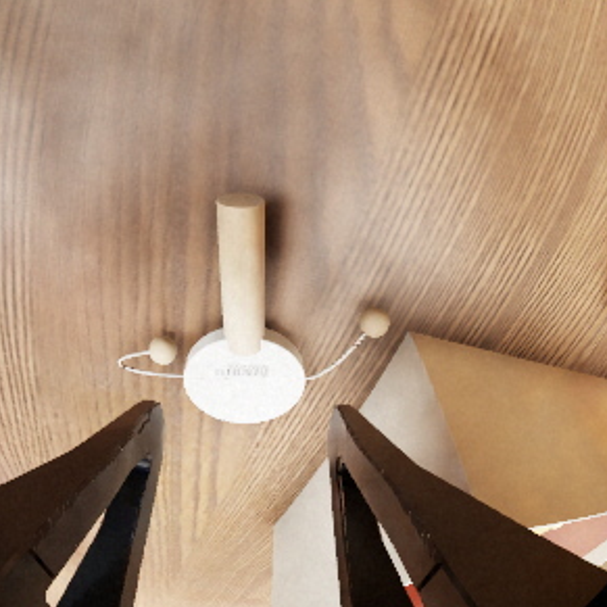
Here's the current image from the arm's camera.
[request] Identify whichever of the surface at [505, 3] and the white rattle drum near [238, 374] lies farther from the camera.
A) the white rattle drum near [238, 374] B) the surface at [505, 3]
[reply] A) the white rattle drum near [238, 374]
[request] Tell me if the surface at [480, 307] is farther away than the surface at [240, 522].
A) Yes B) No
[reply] B) No
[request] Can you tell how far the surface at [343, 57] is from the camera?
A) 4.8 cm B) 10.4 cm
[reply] B) 10.4 cm
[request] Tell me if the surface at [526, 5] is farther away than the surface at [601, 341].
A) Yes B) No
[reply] B) No
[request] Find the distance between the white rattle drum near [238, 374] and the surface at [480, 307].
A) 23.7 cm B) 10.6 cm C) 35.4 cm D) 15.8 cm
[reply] B) 10.6 cm
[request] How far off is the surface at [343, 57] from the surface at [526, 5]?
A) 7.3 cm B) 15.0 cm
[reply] A) 7.3 cm
